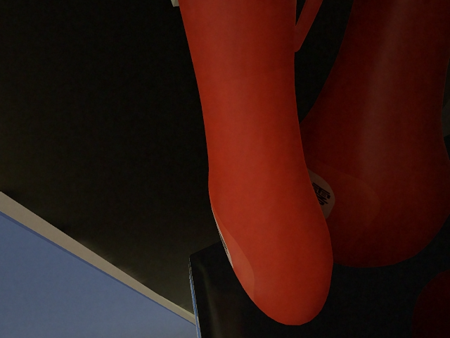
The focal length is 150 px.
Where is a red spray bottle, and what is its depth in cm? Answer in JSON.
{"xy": [273, 248], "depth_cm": 4.5}
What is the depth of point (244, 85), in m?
0.033
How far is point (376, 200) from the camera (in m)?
0.063
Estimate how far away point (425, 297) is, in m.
0.066
